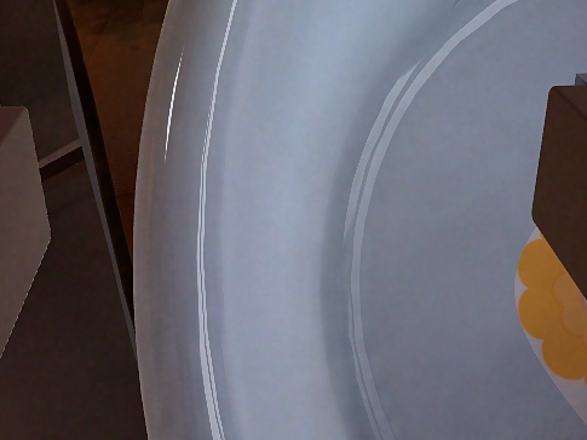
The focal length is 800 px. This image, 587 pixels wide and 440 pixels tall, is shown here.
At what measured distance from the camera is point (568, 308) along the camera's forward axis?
0.886 ft

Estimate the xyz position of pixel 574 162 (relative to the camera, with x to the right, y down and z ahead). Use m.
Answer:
(0.026, -0.005, 0.074)

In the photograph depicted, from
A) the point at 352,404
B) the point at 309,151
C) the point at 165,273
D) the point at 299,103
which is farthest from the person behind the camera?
the point at 352,404

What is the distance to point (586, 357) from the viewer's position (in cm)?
26.8

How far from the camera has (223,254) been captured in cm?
14.1

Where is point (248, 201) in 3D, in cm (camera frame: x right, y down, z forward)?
(-0.9, -0.4, 16.3)

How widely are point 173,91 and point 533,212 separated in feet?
0.25

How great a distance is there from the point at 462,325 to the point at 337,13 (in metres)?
0.12

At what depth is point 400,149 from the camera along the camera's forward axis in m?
0.28

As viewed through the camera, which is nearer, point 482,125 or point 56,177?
point 482,125

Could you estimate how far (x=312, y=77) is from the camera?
0.21 m

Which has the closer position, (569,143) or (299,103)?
(569,143)

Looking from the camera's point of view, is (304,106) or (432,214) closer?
(304,106)

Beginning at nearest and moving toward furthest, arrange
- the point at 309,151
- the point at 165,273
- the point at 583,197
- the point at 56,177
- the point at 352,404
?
the point at 583,197
the point at 165,273
the point at 309,151
the point at 352,404
the point at 56,177

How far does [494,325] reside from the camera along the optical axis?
0.876 feet

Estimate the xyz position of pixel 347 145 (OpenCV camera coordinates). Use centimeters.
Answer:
(1.8, -2.4, 26.3)

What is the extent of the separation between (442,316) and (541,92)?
8.7cm

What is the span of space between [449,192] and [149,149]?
15.5 centimetres

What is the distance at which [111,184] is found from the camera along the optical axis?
0.701 ft

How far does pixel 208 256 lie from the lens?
13.7 centimetres

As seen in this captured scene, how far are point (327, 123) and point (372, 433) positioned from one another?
99 millimetres

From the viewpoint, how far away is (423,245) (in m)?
0.27
